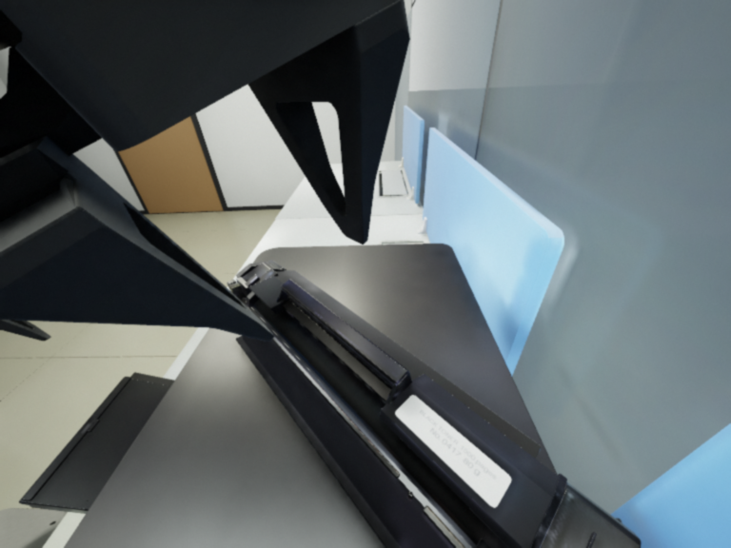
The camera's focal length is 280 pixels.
1. What's the distance from my viewpoint to the spot at (261, 354)? Roughly is fine.
22 cm
2. Report the depth value at the spot at (85, 420). Roughly is fine.
127 cm
3. What depth does the camera see the spot at (384, 309) at? Roughly is fine.
29 cm
